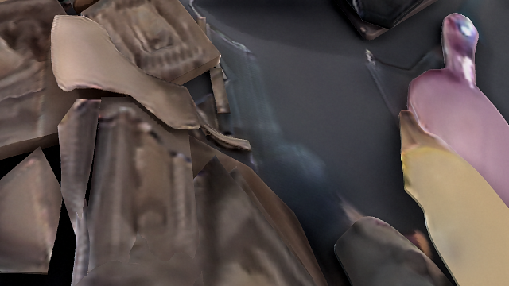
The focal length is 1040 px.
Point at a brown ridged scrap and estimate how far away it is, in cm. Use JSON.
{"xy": [141, 160], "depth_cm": 68.1}
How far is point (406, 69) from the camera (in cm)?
83.1
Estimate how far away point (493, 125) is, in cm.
78.0
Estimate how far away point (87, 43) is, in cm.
74.4
